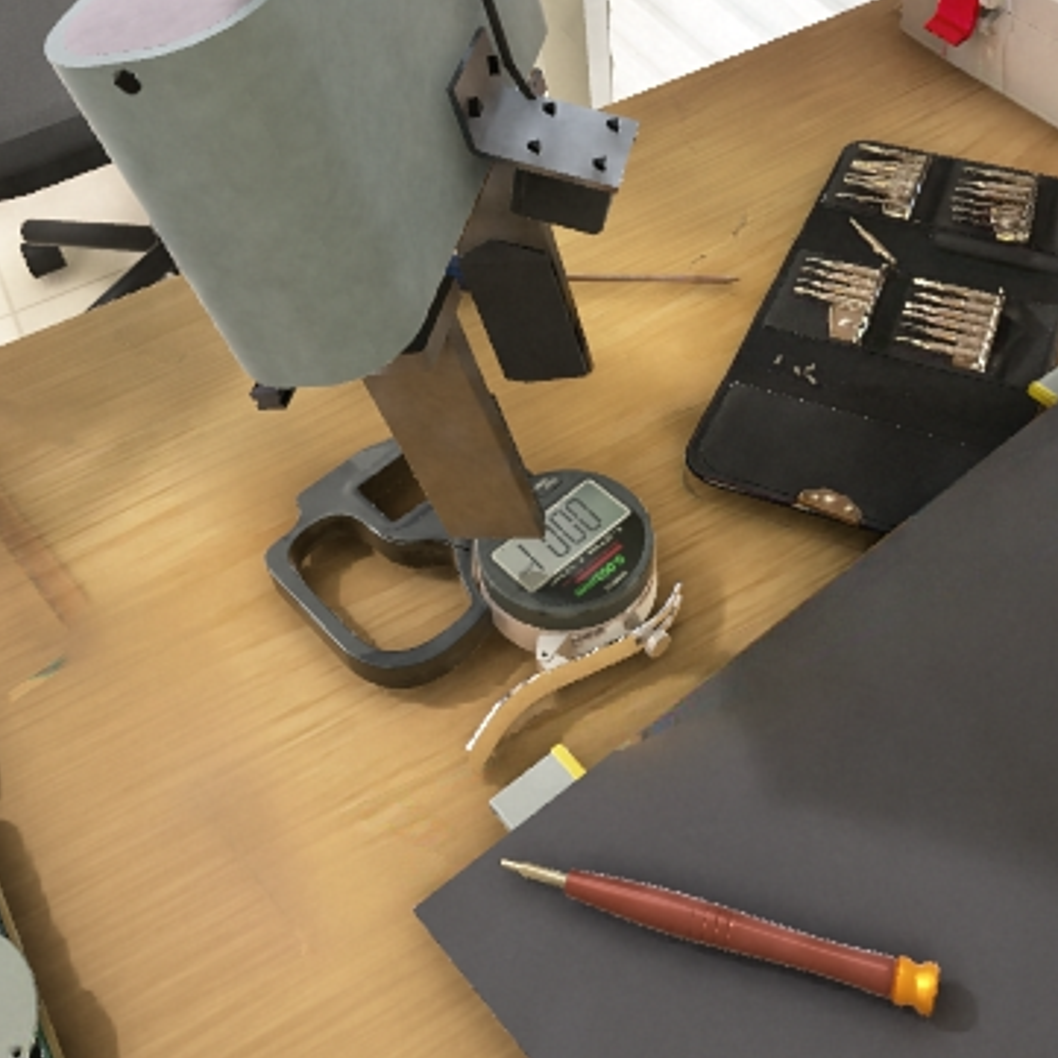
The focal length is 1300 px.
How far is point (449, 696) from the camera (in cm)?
39.6
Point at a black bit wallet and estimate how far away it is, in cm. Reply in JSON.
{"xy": [953, 315], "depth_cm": 47.6}
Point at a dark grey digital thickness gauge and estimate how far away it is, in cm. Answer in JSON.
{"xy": [567, 596], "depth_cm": 38.6}
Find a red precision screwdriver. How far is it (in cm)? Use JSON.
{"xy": [842, 968], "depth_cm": 30.6}
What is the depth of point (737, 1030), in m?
0.307
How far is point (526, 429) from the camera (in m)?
0.466
